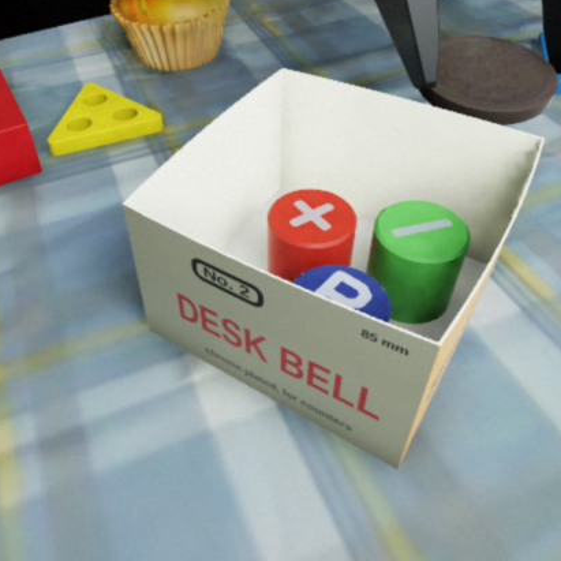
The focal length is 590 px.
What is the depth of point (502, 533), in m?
0.145
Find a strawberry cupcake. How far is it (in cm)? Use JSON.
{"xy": [183, 17], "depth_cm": 29.7}
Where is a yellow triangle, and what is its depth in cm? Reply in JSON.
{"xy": [119, 123], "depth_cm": 27.6}
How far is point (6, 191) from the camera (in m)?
0.257
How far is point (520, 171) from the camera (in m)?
0.179
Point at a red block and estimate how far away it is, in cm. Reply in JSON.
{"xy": [2, 165], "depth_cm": 25.3}
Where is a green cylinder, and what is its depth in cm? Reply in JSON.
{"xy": [419, 279], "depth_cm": 17.4}
